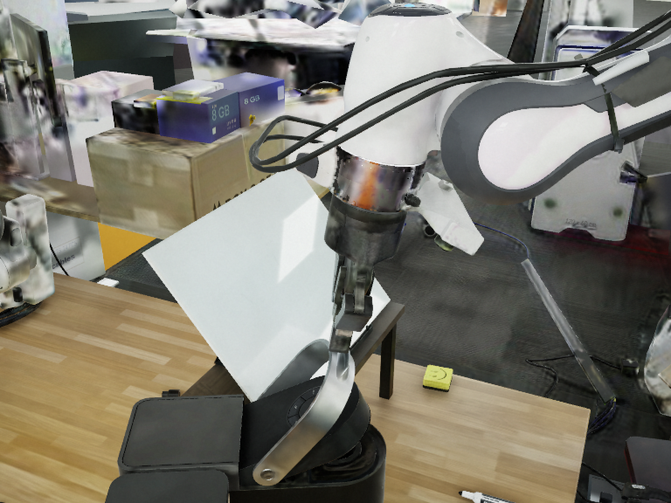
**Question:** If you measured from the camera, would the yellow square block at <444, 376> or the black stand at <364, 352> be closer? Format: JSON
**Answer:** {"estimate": "black stand"}

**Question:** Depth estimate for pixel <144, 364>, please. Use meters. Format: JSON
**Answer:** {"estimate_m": 1.43}

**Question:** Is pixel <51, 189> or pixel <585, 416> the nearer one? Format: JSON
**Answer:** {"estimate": "pixel <585, 416>"}

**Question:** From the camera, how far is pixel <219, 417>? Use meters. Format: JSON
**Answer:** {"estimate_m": 0.82}

